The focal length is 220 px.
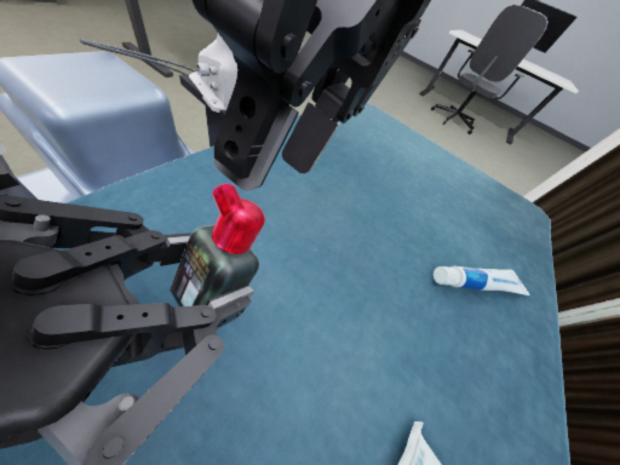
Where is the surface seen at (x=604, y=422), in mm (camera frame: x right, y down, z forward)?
(749, 481, 566)

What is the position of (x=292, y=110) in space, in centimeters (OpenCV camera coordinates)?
(-0.6, -4.2, 7.7)

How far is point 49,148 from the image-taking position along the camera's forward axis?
1.396ft

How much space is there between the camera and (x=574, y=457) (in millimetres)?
579

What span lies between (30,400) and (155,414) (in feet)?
0.121

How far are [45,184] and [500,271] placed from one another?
47.38 inches

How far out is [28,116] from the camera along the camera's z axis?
1.339 feet

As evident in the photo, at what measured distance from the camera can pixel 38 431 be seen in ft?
0.251

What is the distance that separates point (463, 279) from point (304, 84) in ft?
1.302

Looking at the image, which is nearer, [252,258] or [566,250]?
[252,258]

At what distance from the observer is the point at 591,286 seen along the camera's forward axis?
2.365 feet

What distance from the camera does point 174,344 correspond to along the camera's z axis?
0.124 meters

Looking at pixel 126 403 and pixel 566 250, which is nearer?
pixel 126 403

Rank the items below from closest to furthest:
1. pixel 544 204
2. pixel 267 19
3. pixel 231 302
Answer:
pixel 267 19 → pixel 231 302 → pixel 544 204

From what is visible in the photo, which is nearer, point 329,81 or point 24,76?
point 329,81

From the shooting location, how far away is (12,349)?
7.6cm

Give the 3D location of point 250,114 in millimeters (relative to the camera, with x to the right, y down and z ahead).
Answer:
(-21, -41, 77)

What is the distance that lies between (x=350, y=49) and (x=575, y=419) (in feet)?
3.511

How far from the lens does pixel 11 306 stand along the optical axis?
0.084 metres

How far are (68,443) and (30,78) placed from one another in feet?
1.943

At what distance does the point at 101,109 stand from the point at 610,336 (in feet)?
4.474

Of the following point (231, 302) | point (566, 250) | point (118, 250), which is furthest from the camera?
point (566, 250)

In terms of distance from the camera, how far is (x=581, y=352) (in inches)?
26.84
